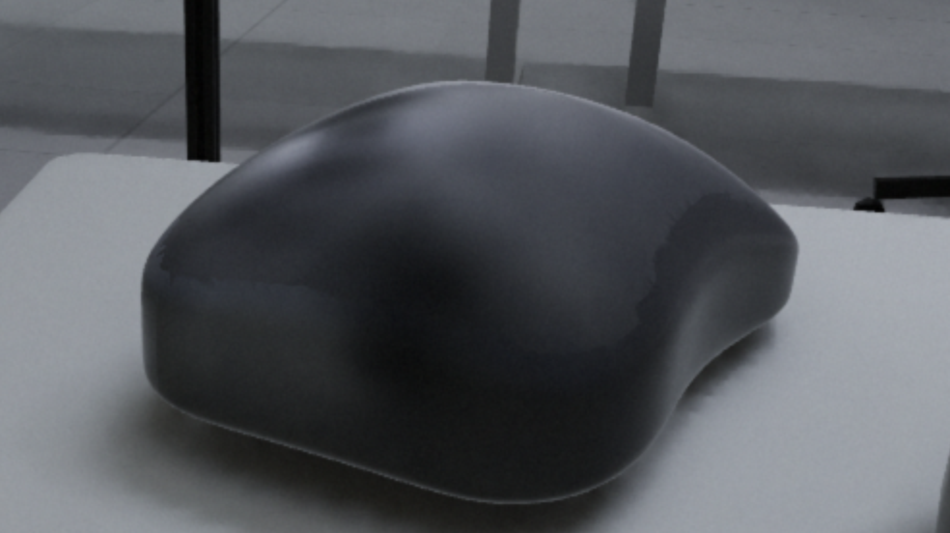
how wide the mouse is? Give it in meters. 0.064
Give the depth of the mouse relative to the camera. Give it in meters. 0.148
